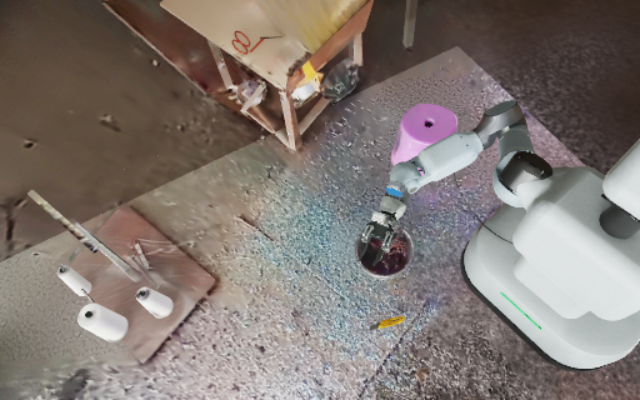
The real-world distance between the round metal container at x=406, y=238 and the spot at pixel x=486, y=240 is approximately 0.332 metres.
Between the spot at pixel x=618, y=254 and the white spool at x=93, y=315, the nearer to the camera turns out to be the spot at pixel x=618, y=254.
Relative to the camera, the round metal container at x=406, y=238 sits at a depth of 1.724 metres.
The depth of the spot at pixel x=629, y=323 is 1.302 metres.
